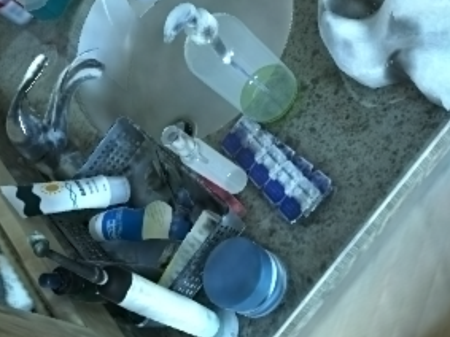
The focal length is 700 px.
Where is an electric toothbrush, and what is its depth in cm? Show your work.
Position in the image: (151, 298)
Edges: (150, 317), (164, 287)
Size in the image = sqrt((164 - 150)^2 + (317 - 287)^2) = 33 px
Physical size: about 2.9 cm
Depth = focal length * physical size / size in the image = 700 * 2.9 / 33 = 61.5 cm
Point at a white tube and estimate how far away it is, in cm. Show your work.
Position in the image: (35, 201)
Edges: (11, 202), (130, 188)
Size in the image = sqrt((130 - 11)^2 + (202 - 188)^2) = 120 px
Physical size: about 13.9 cm
Depth = focal length * physical size / size in the image = 700 * 13.9 / 120 = 81.1 cm
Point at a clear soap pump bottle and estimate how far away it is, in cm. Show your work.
Position in the image: (250, 77)
Edges: (218, 92), (265, 45)
Size in the image = sqrt((265 - 218)^2 + (92 - 45)^2) = 66 px
Physical size: about 7.0 cm
Depth = focal length * physical size / size in the image = 700 * 7.0 / 66 = 74.2 cm
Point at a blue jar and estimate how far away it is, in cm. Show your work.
Position in the image: (240, 259)
Edges: (205, 263), (284, 289)
Size in the image = sqrt((284 - 205)^2 + (289 - 263)^2) = 83 px
Physical size: about 8.3 cm
Depth = focal length * physical size / size in the image = 700 * 8.3 / 83 = 70.0 cm
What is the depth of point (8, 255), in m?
0.703
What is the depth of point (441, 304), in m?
0.958
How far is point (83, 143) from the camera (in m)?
0.958
